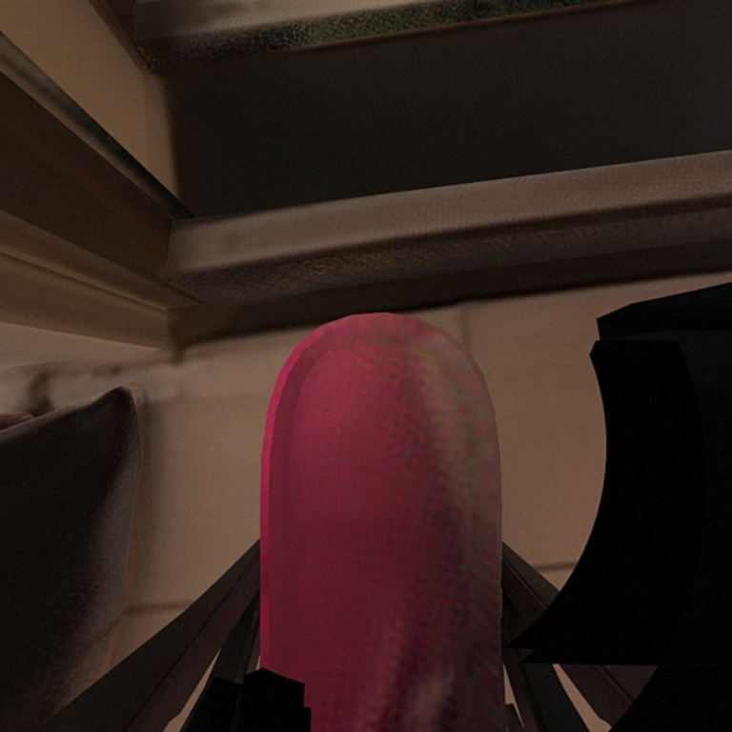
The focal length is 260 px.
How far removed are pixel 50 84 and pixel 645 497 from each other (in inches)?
6.85

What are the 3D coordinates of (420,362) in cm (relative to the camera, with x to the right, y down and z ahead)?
(1.9, -0.1, 8.9)

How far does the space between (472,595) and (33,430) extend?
0.234 metres

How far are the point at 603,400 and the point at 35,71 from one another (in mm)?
169

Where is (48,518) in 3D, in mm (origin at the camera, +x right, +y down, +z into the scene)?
(-161, 78, 133)

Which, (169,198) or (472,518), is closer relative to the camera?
(472,518)

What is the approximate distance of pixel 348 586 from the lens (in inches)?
3.25

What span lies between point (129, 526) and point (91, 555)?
1.8 centimetres

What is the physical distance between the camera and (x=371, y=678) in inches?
3.21

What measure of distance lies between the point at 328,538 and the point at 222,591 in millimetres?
30

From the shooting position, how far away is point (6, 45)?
0.254 feet

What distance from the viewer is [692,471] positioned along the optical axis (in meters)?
0.012

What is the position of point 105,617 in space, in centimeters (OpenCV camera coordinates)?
(-15.5, 15.0, 15.6)

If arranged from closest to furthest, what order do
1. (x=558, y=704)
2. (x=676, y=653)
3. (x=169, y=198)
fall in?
(x=676, y=653) < (x=558, y=704) < (x=169, y=198)

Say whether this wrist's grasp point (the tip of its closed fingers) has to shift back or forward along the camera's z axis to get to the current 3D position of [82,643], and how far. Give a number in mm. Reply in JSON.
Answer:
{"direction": "forward", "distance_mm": 50}

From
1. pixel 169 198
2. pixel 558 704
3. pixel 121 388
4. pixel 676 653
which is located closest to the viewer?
pixel 676 653

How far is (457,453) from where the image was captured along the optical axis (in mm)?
88

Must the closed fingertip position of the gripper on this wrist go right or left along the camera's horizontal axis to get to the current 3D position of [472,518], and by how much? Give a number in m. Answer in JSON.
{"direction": "right", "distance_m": 0.031}

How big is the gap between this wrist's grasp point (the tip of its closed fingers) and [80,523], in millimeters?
167

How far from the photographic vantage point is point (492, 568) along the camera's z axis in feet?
0.266

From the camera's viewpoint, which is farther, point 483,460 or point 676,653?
point 483,460

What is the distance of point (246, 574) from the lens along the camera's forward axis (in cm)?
7.5

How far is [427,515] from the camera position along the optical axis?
0.086m

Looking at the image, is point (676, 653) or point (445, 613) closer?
point (676, 653)

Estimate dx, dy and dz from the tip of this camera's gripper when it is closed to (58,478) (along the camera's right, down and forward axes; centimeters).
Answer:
(-16.7, -0.8, 4.3)

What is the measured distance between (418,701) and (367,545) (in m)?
0.051

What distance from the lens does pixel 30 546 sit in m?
0.127
